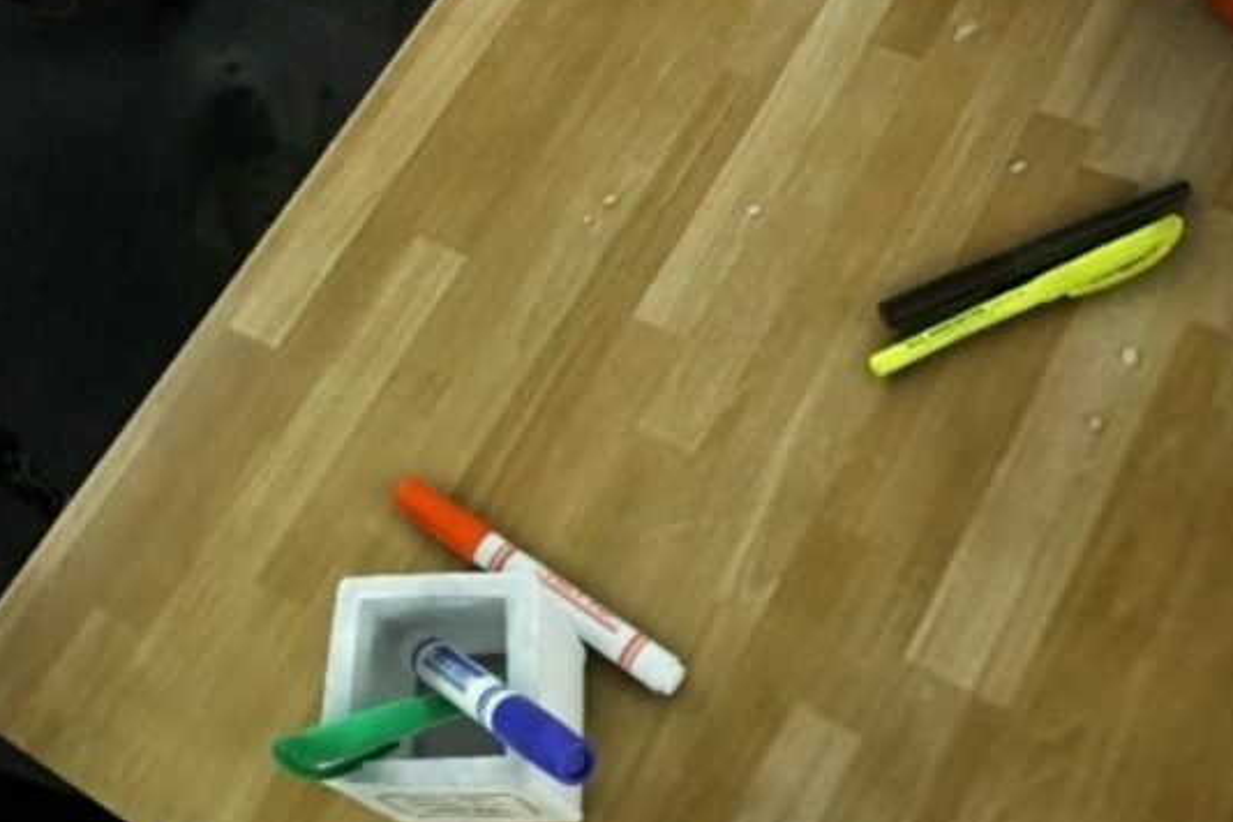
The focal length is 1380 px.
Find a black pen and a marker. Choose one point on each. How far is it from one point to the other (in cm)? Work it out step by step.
Black pen: pixel (931, 312), depth ≈ 55.7 cm
Marker: pixel (490, 553), depth ≈ 53.8 cm
Gap in the image plane ≈ 20.0 cm
Depth gap = 55.7 - 53.8 = 1.9 cm
Total distance = sqrt(gap in the image plane^2 + depth gap^2) = sqrt(20.0^2 + 1.9^2) = 20.1 cm
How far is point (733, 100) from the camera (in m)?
0.62
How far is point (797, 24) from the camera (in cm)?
63.5
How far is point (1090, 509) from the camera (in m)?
0.52
